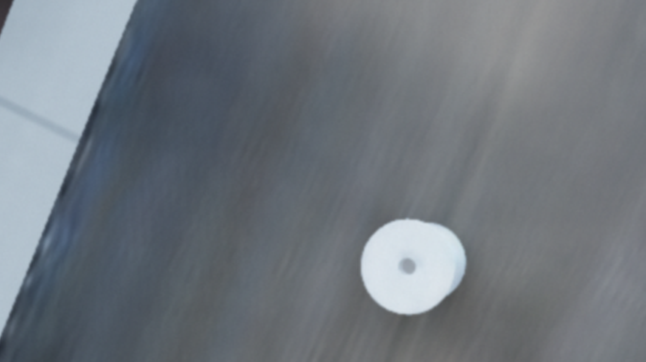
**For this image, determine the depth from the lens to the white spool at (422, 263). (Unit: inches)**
About 7.5 in.

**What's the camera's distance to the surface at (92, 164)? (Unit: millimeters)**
About 283 mm.

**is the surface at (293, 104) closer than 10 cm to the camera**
No.

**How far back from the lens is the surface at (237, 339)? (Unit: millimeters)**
About 256 mm.

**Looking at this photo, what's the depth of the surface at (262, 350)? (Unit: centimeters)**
About 25.3 cm.

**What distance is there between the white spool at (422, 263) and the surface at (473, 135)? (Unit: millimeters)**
About 69 mm.

